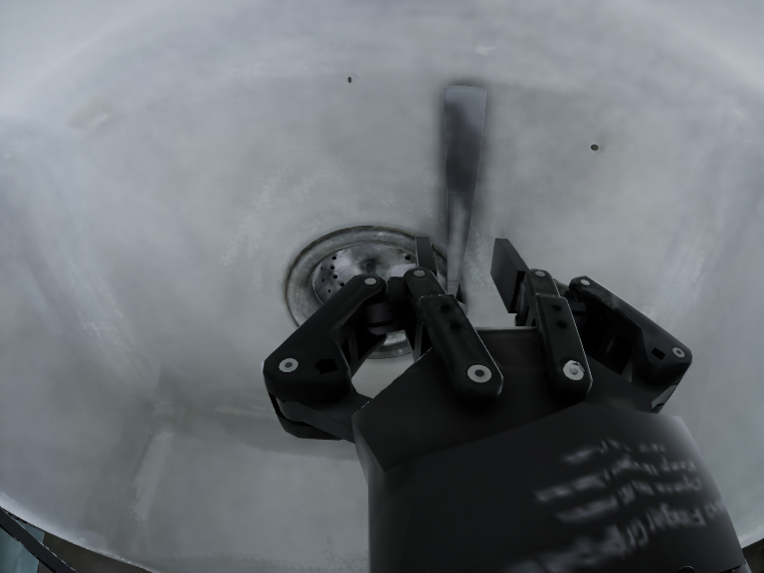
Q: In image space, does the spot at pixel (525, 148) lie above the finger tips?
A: Yes.
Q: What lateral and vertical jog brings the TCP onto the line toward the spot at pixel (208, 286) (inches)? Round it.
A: Left by 6 in, down by 1 in.
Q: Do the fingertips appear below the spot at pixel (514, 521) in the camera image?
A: No.
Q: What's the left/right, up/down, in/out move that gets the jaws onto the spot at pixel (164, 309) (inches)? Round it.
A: Left by 8 in, down by 2 in, forward by 1 in.
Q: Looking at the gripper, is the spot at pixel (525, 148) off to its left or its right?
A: Right.
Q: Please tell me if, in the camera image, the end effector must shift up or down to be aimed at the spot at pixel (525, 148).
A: Up.
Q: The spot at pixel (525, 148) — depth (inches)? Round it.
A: 6 in.
